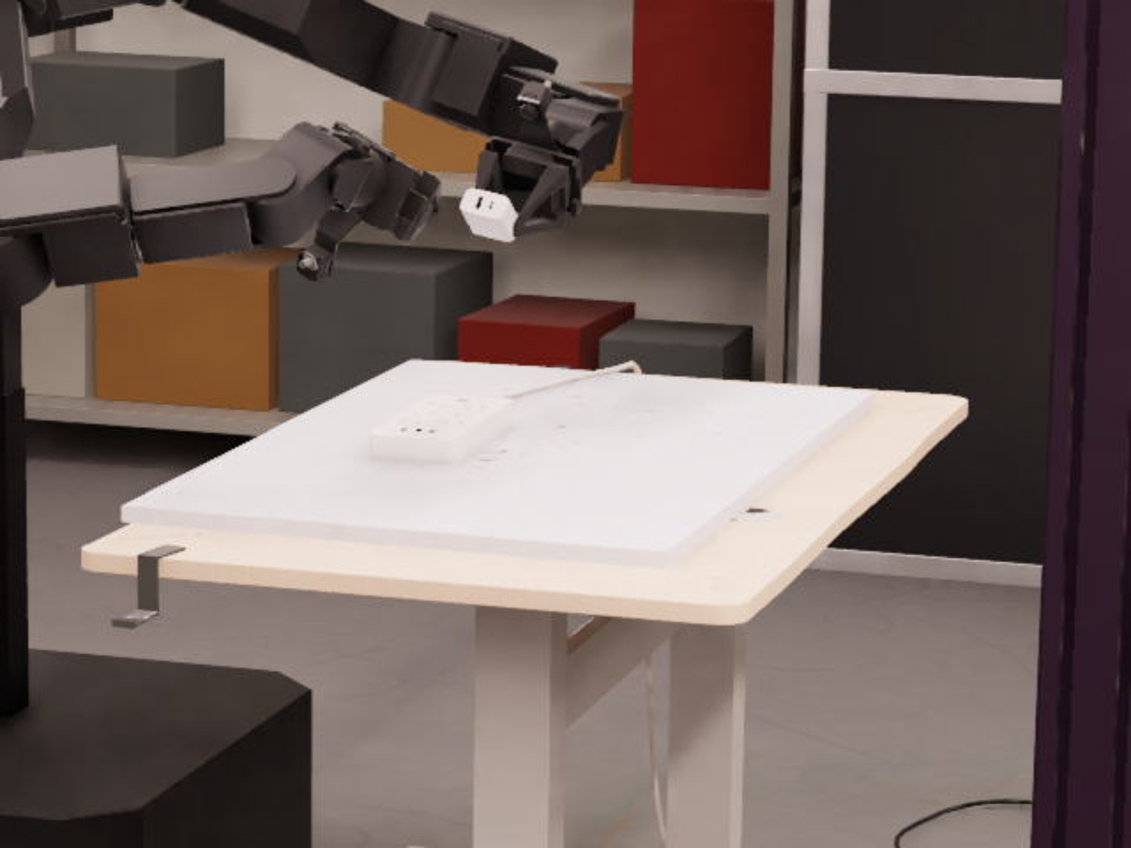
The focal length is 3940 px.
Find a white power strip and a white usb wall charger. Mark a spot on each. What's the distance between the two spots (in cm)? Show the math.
White power strip: pixel (470, 419), depth ≈ 380.7 cm
White usb wall charger: pixel (483, 218), depth ≈ 387.9 cm
Difference in the image plane ≈ 19.9 cm
Depth difference = 387.9 − 380.7 = 7.2 cm
Straight-line distance = √(difference in the image plane² + depth difference²) = √(19.9² + 7.2²) = 21.2 cm
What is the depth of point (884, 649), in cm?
556.5
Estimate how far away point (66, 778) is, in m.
3.991
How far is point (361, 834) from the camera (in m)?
4.657
